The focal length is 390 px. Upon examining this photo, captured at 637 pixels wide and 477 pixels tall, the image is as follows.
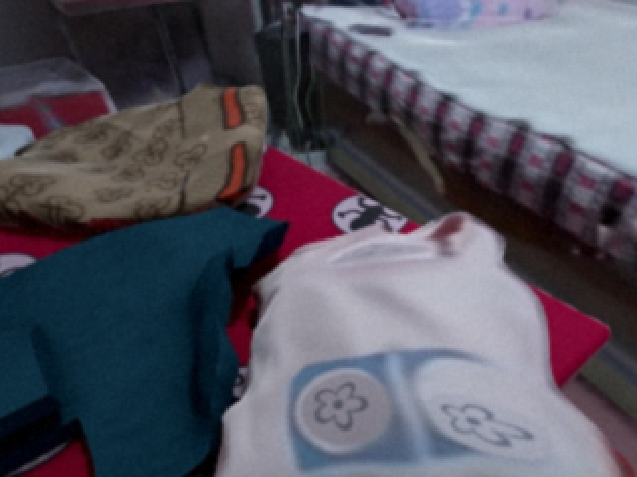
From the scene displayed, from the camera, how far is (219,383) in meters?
0.319

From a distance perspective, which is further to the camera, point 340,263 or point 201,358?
point 340,263

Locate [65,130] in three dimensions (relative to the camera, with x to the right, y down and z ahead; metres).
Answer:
(-0.413, -0.168, 0.855)

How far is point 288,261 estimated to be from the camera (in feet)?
1.446

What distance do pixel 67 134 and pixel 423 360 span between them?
803mm

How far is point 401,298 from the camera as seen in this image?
0.312 m

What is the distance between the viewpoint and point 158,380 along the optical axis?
385mm

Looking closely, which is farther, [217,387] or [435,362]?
[217,387]

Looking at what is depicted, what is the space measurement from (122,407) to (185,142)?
0.461m

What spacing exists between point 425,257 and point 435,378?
0.450 feet

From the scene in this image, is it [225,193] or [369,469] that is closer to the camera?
[369,469]

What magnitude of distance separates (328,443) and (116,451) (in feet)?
0.633

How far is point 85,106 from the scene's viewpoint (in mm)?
1381

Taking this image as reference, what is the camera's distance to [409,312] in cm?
29.6

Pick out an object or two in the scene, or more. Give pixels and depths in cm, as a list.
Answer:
- brown patterned garment (207,166): 65.9 cm
- teal garment (3,348): 40.0 cm

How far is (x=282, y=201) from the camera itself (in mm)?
651

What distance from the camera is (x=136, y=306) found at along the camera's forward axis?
466 mm

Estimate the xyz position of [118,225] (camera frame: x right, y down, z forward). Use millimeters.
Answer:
(-251, -3, 618)
